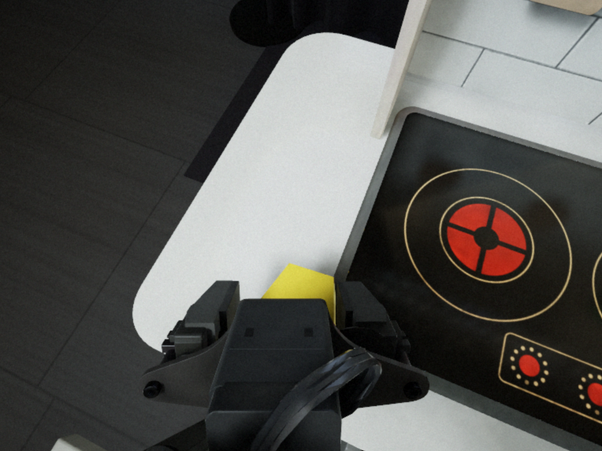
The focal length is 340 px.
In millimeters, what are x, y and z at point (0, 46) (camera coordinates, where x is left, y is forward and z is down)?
(974, 1087, -583)

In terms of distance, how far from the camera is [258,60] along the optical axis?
3.436 ft

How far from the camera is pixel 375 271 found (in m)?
0.214

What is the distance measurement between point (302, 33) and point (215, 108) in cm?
39.7

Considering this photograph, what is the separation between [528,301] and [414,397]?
5.35 inches

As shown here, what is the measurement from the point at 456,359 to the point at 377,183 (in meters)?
0.121

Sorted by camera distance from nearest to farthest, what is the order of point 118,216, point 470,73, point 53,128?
point 470,73, point 118,216, point 53,128

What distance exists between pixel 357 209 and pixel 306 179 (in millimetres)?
43

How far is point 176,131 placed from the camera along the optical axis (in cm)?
94.8

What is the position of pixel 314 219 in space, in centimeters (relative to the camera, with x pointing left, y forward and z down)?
(-1.0, 23.2, -0.4)

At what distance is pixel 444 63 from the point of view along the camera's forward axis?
0.265 metres

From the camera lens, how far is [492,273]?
21.3 centimetres

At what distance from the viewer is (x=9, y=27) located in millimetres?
1120

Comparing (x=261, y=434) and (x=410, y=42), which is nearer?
(x=261, y=434)

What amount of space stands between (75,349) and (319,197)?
0.753 metres

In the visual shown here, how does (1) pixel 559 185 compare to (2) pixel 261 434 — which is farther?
(1) pixel 559 185

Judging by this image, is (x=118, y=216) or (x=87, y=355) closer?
(x=87, y=355)

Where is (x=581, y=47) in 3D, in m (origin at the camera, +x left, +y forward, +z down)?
(-0.183, 0.219, -0.116)

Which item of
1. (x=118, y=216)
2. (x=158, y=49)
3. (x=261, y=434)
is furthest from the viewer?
(x=158, y=49)

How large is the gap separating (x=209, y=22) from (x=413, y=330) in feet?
4.083

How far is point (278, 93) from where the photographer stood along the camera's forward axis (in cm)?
27.7

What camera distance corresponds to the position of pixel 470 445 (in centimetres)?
18.0

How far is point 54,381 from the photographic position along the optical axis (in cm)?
69.9
